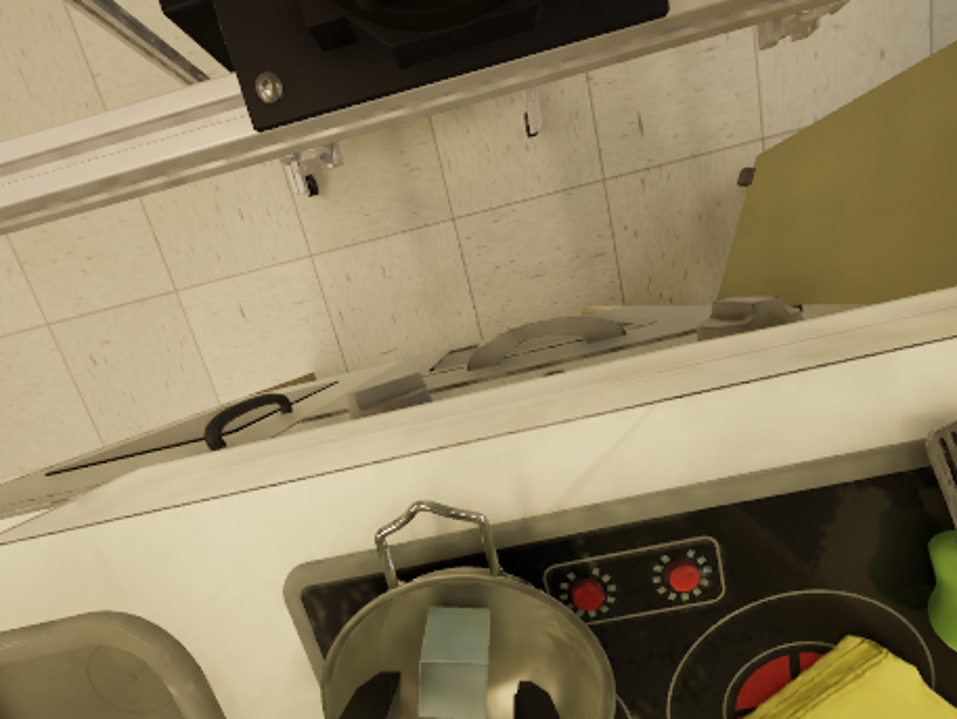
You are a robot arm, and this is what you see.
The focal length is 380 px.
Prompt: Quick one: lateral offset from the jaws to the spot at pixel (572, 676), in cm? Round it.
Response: 4 to the right

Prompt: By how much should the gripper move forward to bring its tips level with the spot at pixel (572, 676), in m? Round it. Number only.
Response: 0.02

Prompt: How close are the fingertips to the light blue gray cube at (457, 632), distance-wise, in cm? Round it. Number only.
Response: 2

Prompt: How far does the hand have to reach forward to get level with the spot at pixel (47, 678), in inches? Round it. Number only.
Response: 5

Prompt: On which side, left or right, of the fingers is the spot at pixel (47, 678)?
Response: left

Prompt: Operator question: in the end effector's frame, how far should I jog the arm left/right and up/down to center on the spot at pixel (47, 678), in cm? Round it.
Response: 28 to the left and 9 down

